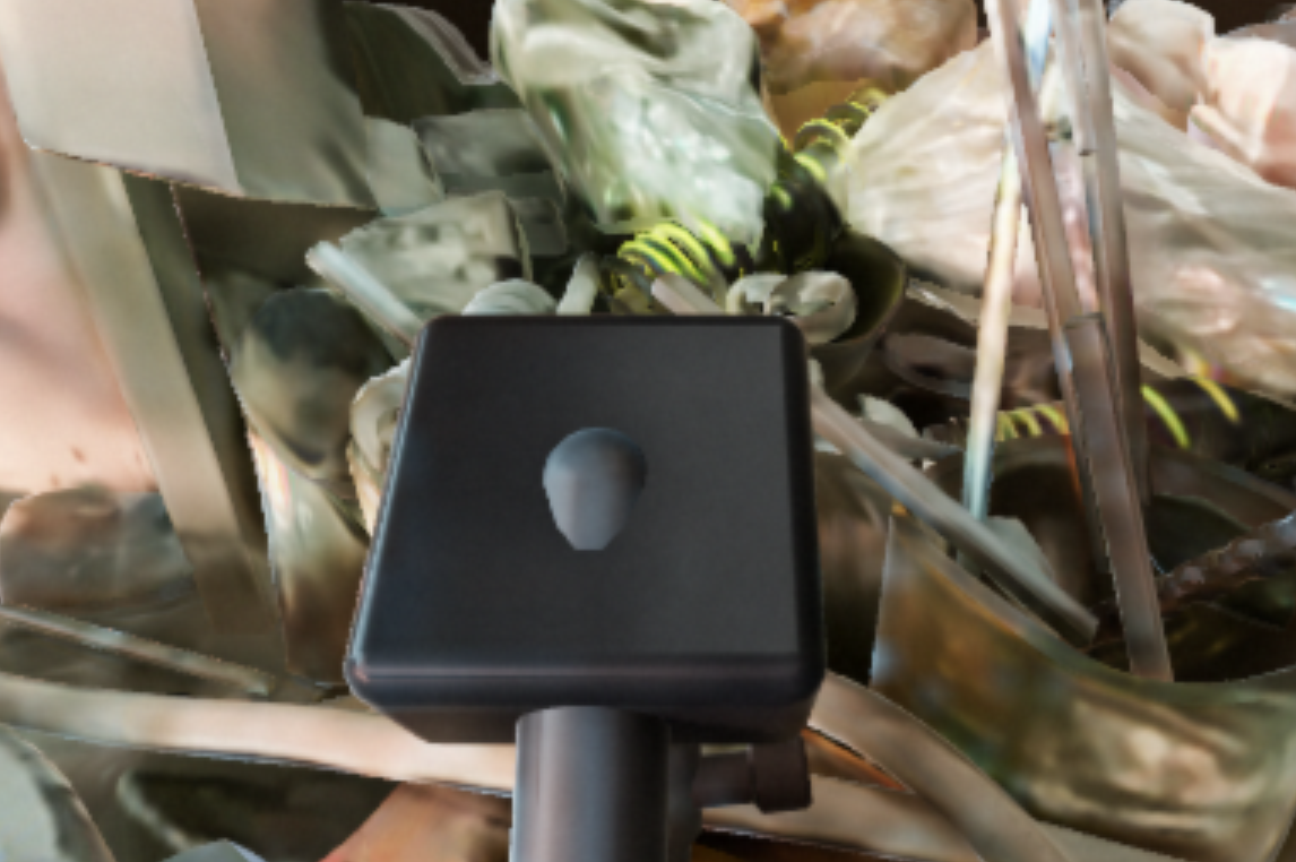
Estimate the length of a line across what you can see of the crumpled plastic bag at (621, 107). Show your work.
Real span: about 12.6 cm
Edges: (506, 84), (783, 140)
Span in the image = sqrt((783 - 506)^2 + (140 - 84)^2) = 283 px
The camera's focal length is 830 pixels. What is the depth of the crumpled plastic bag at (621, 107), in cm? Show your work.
Distance from the camera = focal length * real span / span in the image = 830 * 12.6 / 283 = 37.0 cm
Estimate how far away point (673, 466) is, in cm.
7.8
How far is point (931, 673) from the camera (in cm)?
27.2
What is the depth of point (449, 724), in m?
0.076
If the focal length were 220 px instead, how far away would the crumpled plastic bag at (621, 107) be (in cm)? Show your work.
Distance from the camera = focal length * real span / span in the image = 220 * 12.6 / 283 = 9.8 cm
